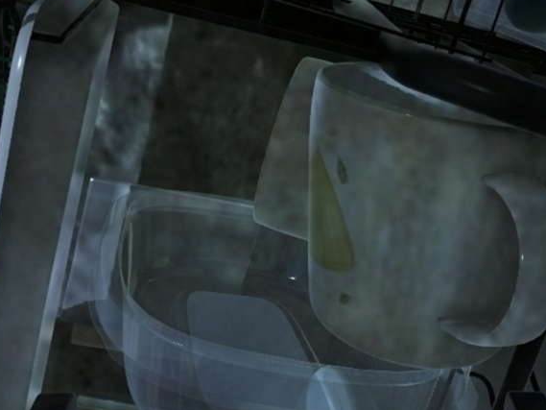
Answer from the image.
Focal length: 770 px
**Question:** For this image, determine the depth of the surface at (172,81).
A: 499mm
B: 285mm
C: 1536mm
D: 876mm
**Answer:** A

**Question:** In this picture, how far from the camera is the surface at (111,171)?
A: 982mm
B: 522mm
**Answer:** B

**Question:** Okay, how far behind the surface at (494,269) does the surface at (64,301) sit?
A: 285mm
B: 147mm
C: 552mm
**Answer:** A

**Question:** From this vantage point, how far off is the surface at (381,91)?
A: 169mm
B: 342mm
**Answer:** B

**Question:** What's the camera's distance to the surface at (3,286)?
A: 288mm
B: 139mm
**Answer:** A

**Question:** Give me the depth of the surface at (505,299).
A: 280mm
B: 479mm
**Answer:** A

